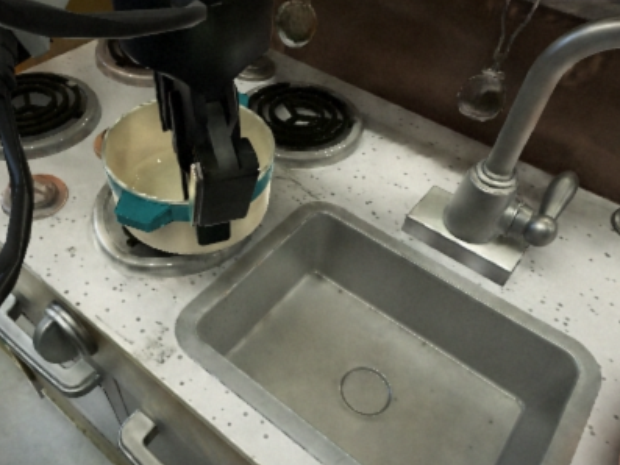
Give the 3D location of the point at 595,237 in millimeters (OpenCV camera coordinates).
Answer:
(240, 5, 462)

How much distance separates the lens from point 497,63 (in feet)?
1.40

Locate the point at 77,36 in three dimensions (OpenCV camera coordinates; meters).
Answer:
(-0.047, -0.040, 0.102)

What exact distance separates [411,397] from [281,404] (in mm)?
135

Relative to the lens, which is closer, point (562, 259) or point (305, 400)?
point (305, 400)

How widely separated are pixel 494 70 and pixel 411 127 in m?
0.12

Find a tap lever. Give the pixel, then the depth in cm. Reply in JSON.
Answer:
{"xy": [534, 236], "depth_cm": 39.0}

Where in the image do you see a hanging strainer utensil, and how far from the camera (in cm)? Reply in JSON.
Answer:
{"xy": [295, 8], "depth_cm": 50.9}

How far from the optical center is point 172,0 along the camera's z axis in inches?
7.20

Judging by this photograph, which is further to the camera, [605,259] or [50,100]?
[50,100]

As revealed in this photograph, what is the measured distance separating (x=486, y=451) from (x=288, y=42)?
1.323ft

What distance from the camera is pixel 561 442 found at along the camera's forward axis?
0.33m

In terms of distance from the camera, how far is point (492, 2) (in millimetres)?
461

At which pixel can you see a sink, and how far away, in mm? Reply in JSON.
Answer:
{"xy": [453, 429], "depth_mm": 400}

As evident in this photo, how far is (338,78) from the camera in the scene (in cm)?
59.6

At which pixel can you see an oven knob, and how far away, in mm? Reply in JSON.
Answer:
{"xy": [58, 350], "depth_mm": 391}

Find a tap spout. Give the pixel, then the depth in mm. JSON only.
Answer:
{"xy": [567, 49], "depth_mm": 314}

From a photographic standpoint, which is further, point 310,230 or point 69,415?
point 69,415

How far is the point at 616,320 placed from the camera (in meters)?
0.40

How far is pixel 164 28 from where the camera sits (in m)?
0.13

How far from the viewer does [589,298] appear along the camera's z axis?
0.41 metres

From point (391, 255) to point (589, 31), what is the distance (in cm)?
19.8

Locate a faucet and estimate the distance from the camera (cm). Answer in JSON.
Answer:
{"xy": [489, 212], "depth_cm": 39.2}
